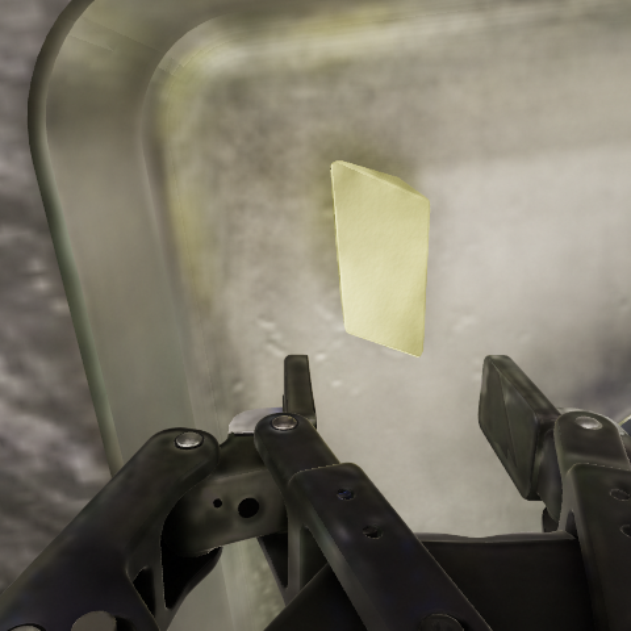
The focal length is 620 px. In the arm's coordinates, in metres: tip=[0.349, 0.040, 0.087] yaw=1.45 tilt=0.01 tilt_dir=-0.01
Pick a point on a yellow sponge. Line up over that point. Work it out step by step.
Yellow sponge: pixel (385, 220)
Going straight down, the gripper lands at: (356, 285)
Gap right in the picture ~ 0.012 m
Gap up in the picture ~ 0.026 m
Picture right, in the arm's axes = (cos(yaw), sin(yaw)) = (cos(1.45), sin(1.45)) = (0.121, 0.993)
Picture up, in the arm's axes = (-sin(yaw), cos(yaw)) = (-0.993, 0.121)
Move = gap right * picture right + gap up * picture up = 0.012 * (0.121, 0.993) + 0.026 * (-0.993, 0.121) = (-0.024, 0.015) m
Target = tip + move = (0.349, 0.040) + (-0.024, 0.015) = (0.325, 0.055) m
Distance to move = sqrt((-0.024)**2 + 0.015**2) = 0.028 m
Lined up before the move (within 0.02 m)? 0.028 >= 0.02, so no
